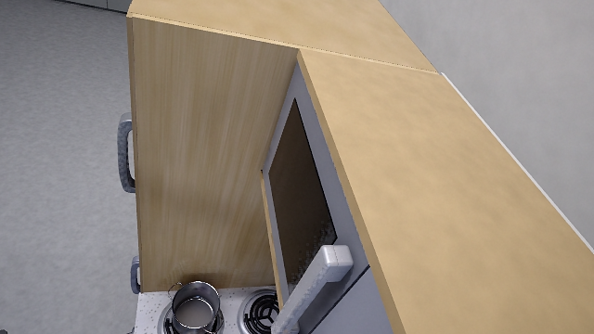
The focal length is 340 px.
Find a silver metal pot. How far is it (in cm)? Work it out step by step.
Location: (192, 299)
Endpoints: (172, 311), (219, 304)
Size in the image = √((219 - 172)² + (311 - 304)²) = 48 px
Physical size ≈ 10.3 cm
Distance = focal length × physical size / size in the image = 340 × 10.3 / 48 = 73.0 cm
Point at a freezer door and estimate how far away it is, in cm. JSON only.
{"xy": [127, 123], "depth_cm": 48.5}
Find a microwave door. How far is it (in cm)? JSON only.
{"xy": [300, 216], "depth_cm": 35.1}
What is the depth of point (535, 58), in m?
0.44
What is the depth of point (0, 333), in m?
0.62
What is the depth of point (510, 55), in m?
0.48
